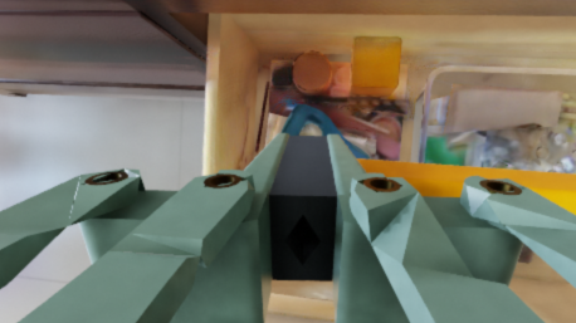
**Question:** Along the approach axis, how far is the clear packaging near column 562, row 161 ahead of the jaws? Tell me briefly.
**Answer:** 20.2 centimeters from the fingertips.

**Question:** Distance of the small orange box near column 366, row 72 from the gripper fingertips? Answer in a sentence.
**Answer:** The gap is 24.5 centimeters.

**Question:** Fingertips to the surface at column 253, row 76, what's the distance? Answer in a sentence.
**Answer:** It measures 30.0 centimeters.

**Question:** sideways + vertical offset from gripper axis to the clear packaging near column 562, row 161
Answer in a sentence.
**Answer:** The gripper should go 28.0 centimeters right and 6.6 centimeters down.

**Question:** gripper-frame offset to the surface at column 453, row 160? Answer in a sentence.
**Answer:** Measured from the fingertips in the gripper's own frame, the surface at column 453, row 160 lies 16.3 centimeters right, 6.8 centimeters down and 20.9 centimeters forward.

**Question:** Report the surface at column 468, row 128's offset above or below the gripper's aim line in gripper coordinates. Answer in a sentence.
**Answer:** The gripper's vertical error to the surface at column 468, row 128, expressed in its own frame, is 3.2 centimeters down.

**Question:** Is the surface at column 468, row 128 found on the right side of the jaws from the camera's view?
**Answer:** Yes.

